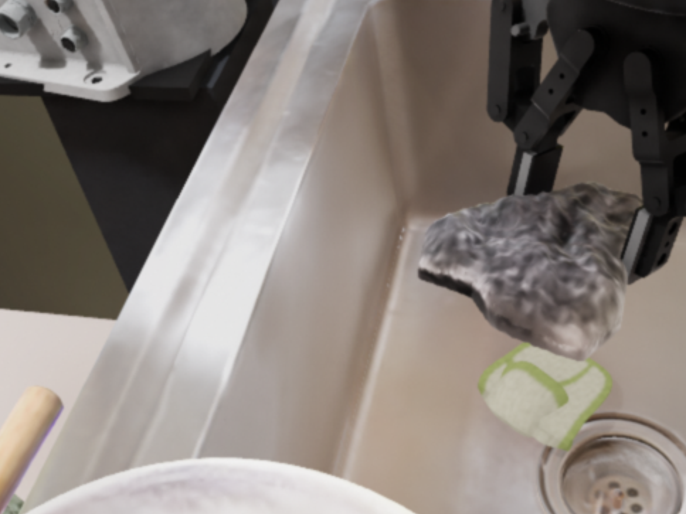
[INFO] the basin drain strainer at (620, 494) ↔ the green white scrap at (542, 392) distance: 0.09 m.
[INFO] the wooden rolling pin at (0, 472) camera depth: 0.68 m.
[INFO] the spot at (170, 486) distance to camera: 0.26 m.
[INFO] the basin drain strainer at (620, 494) depth: 0.67 m.
[INFO] which nearer the spot at (598, 344) or the green white scrap at (542, 392): The spot at (598, 344).
[INFO] the spot at (153, 203) distance to camera: 0.74 m.
[INFO] farther object (the spot at (323, 152) | the spot at (583, 252)): The spot at (323, 152).
[INFO] the spot at (488, 225) depth: 0.42 m.
